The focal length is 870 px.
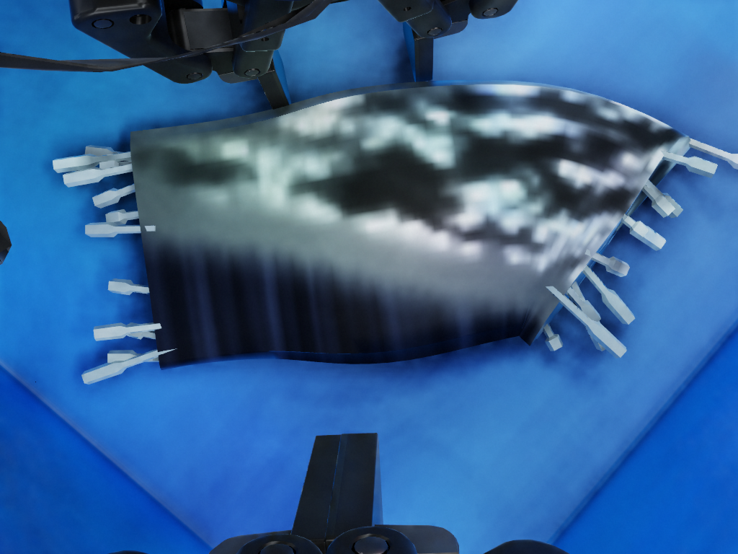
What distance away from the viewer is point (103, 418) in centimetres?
33.8

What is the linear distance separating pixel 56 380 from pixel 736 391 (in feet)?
0.811

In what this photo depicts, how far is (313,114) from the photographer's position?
310 mm

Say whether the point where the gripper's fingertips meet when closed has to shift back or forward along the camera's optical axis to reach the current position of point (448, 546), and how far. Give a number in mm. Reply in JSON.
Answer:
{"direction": "back", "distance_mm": 37}

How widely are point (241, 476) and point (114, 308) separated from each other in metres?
0.081

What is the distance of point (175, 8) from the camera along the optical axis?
280mm

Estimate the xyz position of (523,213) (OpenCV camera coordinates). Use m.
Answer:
(0.053, -0.022, 0.302)

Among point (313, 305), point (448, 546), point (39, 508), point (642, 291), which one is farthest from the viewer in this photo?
point (642, 291)

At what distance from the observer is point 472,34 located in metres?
0.331

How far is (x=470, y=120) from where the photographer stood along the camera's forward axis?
0.304 meters

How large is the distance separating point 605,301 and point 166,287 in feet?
0.522

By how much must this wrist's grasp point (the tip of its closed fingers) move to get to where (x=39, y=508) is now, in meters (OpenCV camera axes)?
(-0.097, 0.032, 0.104)

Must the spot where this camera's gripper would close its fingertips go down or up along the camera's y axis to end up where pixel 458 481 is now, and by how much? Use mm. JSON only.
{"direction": "down", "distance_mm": 40}

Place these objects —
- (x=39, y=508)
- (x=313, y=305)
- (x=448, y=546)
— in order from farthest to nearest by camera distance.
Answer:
(x=313, y=305) > (x=39, y=508) > (x=448, y=546)

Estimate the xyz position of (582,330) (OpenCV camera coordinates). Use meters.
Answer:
(0.081, 0.020, 0.329)

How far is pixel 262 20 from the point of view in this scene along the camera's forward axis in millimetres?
245

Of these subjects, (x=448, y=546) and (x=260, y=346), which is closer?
(x=448, y=546)

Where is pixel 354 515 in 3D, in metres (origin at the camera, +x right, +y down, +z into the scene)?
(-0.002, 0.035, 0.128)

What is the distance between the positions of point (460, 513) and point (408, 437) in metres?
0.035

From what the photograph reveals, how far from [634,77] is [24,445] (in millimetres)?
255

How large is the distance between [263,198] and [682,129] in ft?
0.519

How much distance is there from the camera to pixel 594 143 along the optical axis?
0.305m

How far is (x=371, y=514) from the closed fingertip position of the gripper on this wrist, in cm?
3.3

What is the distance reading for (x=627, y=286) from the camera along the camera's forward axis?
32.8 centimetres

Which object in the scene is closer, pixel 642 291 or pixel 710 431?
pixel 710 431

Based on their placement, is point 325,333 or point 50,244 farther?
point 50,244

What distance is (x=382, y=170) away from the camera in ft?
0.984
